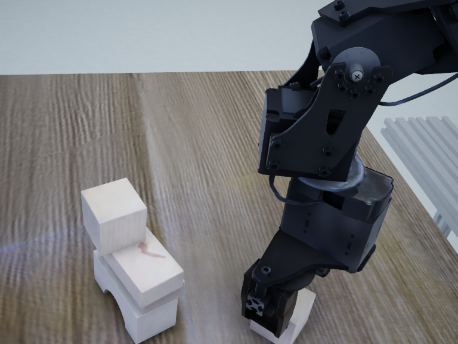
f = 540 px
Quick one: depth of the white block at pixel [119, 221]? Tell me briefly.
Depth: 12.0 inches.
How far off is the wooden arch block at pixel [103, 273] from the white block at pixel [119, 221]? Tell me briefly.
2.6 inches or so.
gripper aperture needed for the flat wooden block at pixel [164, 275]? Tell me briefly.
Approximately 1.3 inches.
How far off is the wooden arch block at pixel [103, 273] from whoever took this picture? Tell me briefly.
Maybe 14.0 inches.
